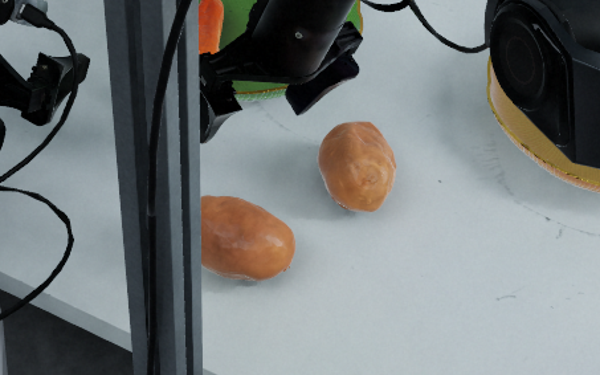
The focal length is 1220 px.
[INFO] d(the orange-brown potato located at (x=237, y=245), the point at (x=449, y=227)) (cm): 20.0
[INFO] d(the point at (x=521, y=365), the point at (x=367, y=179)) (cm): 19.6
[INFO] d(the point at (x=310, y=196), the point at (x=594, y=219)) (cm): 24.7
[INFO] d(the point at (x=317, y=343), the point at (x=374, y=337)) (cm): 4.6
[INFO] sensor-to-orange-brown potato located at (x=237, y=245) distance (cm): 95.0
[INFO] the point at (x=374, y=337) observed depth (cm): 95.5
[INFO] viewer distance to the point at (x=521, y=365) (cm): 94.3
